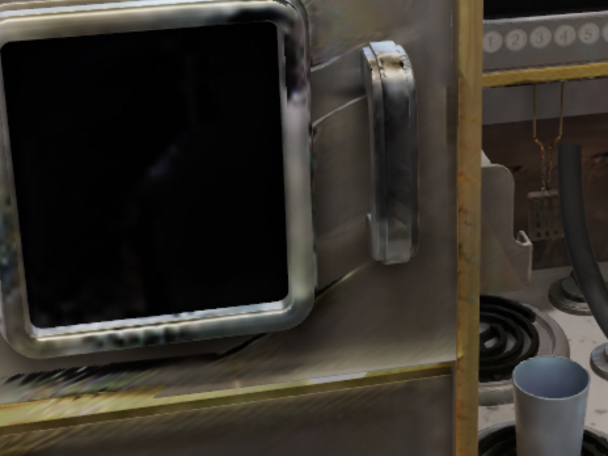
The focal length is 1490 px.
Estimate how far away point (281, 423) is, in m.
0.764
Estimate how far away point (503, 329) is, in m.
1.114
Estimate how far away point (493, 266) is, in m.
0.769
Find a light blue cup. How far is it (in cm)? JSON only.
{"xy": [556, 454], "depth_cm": 91.9}
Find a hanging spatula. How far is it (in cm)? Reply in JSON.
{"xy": [532, 233], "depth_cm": 113.0}
